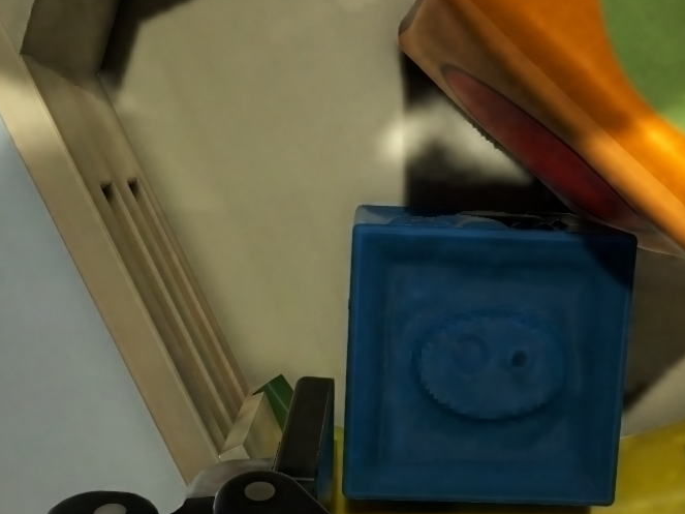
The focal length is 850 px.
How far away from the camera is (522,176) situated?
0.211 m

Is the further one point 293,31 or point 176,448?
point 293,31

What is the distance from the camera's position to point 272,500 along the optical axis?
11.1 centimetres

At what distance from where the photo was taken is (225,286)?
21.7cm

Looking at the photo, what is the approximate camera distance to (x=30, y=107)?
16.4 centimetres

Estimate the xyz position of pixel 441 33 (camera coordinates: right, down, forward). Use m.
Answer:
(0.017, -0.039, 0.149)

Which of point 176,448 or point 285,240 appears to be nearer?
point 176,448

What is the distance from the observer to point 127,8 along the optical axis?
209mm

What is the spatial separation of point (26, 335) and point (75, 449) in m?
0.033

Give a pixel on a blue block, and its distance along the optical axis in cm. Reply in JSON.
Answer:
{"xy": [438, 371], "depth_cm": 16.6}

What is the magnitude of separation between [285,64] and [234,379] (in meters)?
0.078

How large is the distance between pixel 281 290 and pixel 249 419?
0.039m

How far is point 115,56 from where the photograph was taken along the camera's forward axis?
210mm

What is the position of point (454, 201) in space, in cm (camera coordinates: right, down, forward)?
(2.8, -1.4, 21.2)

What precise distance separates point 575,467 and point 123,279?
9.7 centimetres

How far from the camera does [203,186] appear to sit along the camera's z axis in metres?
0.214

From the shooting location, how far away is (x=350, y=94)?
0.210 metres

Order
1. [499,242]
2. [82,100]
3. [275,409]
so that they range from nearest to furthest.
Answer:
[499,242]
[82,100]
[275,409]
